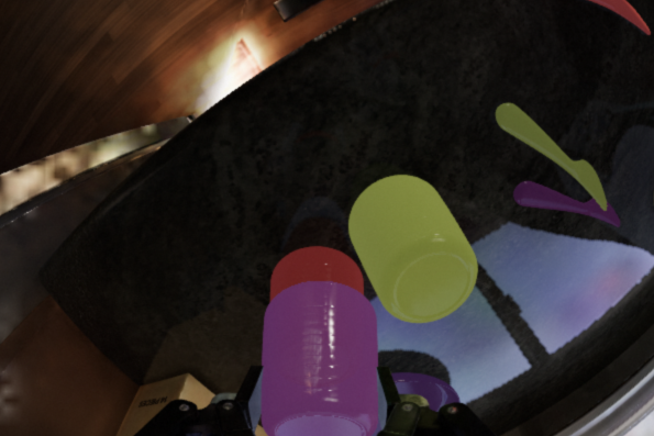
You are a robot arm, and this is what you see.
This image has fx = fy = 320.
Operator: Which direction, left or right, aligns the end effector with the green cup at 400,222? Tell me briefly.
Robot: I'm going with right.
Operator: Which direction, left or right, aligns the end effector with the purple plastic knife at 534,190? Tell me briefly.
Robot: I'm going with right.
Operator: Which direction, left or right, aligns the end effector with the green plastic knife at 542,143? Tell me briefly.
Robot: I'm going with right.
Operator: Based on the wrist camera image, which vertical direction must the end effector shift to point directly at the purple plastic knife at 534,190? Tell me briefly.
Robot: Needs to go up.
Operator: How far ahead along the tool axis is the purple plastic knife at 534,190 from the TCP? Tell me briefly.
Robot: 6.0 cm.
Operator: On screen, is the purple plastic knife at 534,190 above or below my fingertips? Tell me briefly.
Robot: The purple plastic knife at 534,190 appears above the fingertips in the frame.
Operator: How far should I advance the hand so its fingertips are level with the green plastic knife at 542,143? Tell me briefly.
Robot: 4.6 cm more.
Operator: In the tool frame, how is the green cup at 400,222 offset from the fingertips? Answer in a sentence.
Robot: It's 4.4 cm to the right, 8.9 cm up and 0.9 cm forward in the gripper's frame.
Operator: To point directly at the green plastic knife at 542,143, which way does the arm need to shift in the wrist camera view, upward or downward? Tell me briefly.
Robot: Nudge it up.
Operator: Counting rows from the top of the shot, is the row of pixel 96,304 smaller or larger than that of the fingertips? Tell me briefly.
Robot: The row number is smaller for pixel 96,304.
